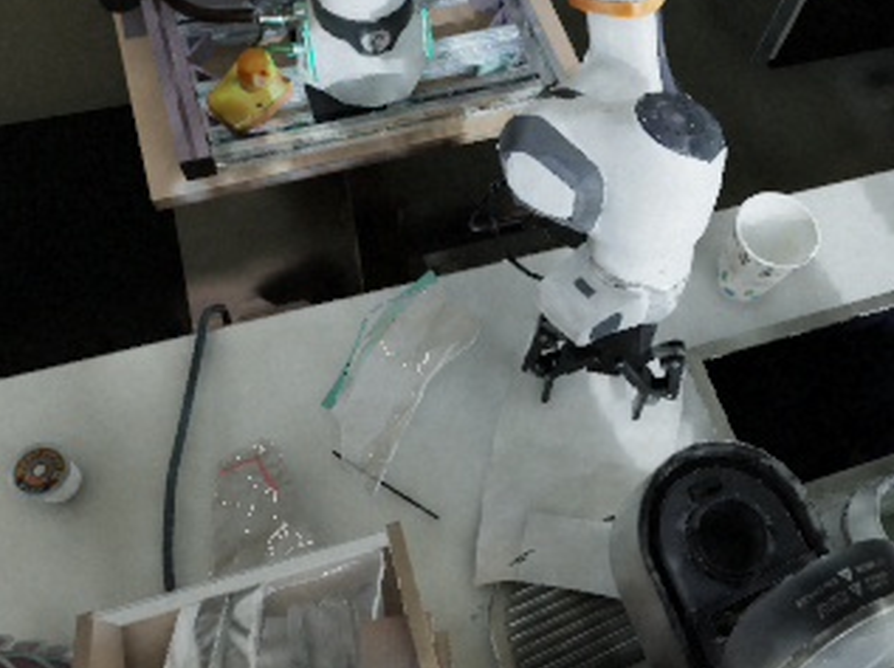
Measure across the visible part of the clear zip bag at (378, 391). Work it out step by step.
Actual span ≈ 18.3 cm
Edge pixels: (341, 449), (444, 290)
Span in the image = sqrt((444 - 341)^2 + (449 - 290)^2) = 189 px
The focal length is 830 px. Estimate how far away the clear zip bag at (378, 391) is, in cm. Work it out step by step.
Depth = focal length * actual span / span in the image = 830 * 18.3 / 189 = 80.4 cm
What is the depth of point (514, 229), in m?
1.948
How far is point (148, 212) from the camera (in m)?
1.851
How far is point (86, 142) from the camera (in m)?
1.914
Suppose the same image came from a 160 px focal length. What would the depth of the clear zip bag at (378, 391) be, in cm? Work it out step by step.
Depth = focal length * actual span / span in the image = 160 * 18.3 / 189 = 15.5 cm
